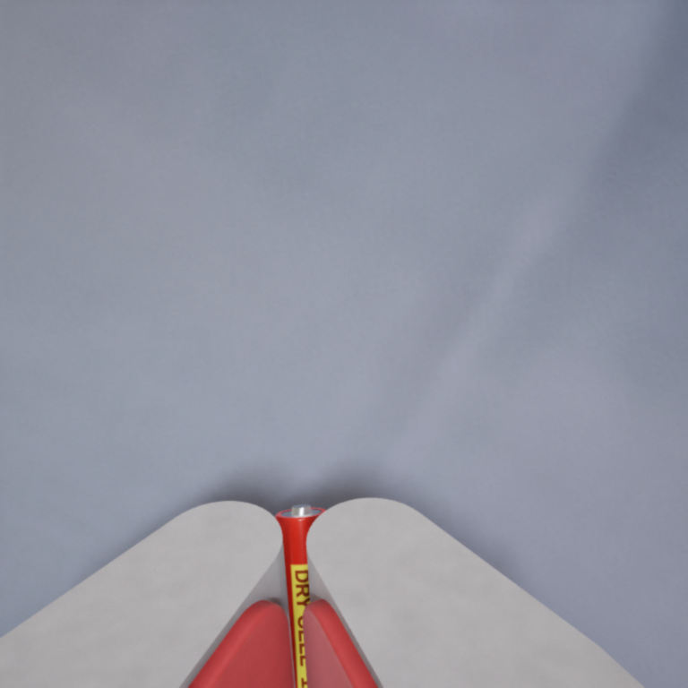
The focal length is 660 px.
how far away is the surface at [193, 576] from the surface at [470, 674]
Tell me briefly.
Close to 3.9 centimetres.

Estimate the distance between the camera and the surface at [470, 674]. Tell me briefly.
About 7.6 centimetres.

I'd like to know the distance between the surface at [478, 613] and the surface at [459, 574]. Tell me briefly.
About 0.7 centimetres, straight-line.

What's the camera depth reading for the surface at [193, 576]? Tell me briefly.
Roughly 9.1 centimetres from the viewpoint.

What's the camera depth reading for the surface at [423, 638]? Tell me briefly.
8.1 centimetres from the camera.

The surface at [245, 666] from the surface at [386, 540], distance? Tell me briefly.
Around 2.6 centimetres.

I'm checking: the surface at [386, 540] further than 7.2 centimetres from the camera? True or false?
True.

